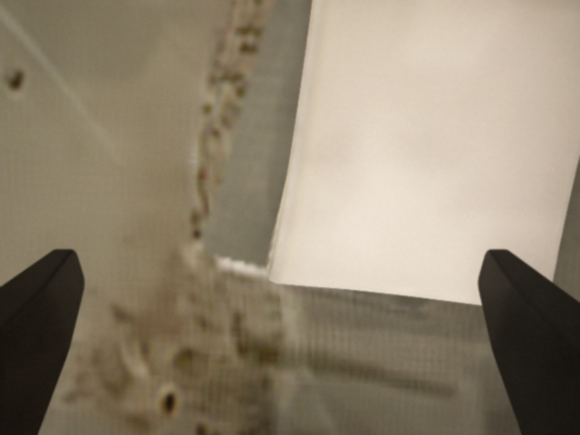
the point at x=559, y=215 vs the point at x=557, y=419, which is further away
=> the point at x=559, y=215
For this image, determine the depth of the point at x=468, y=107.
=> 154 millimeters
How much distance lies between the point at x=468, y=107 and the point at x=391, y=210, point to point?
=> 37 millimeters
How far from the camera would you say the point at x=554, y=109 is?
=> 153 millimeters
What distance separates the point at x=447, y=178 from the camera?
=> 156 millimeters
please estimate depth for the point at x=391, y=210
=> 157 millimeters
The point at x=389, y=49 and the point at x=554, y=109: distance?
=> 51 millimeters
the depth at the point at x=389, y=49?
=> 153 millimeters
